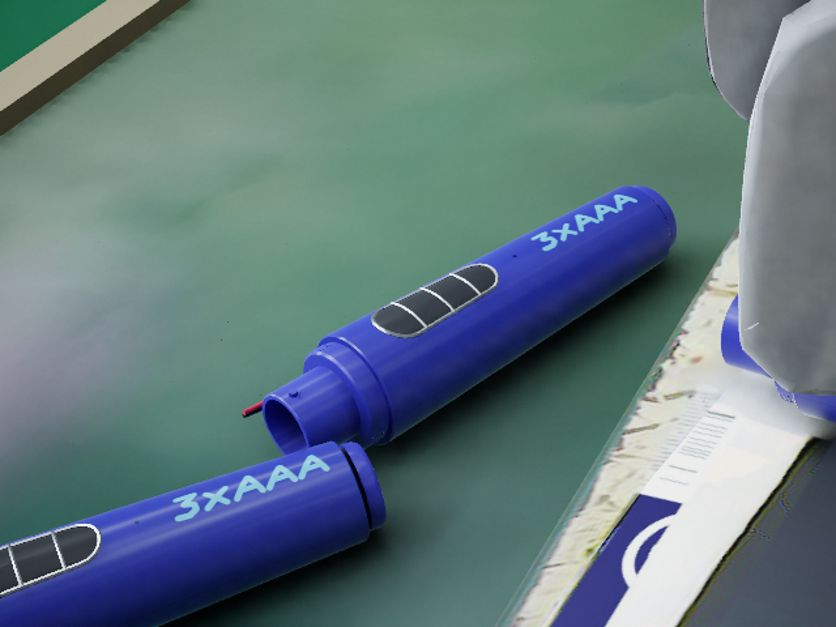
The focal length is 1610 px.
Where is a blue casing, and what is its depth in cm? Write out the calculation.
Position in the image: (542, 293)
Edges: (435, 279), (495, 372)
Size in the image = √((495 − 435)² + (372 − 279)²) = 111 px
True size ≈ 3.7 cm
Depth = focal length × true size / size in the image = 1610 × 3.7 / 111 = 53.7 cm
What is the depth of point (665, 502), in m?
0.467
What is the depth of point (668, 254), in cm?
61.2
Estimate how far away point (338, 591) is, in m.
0.479
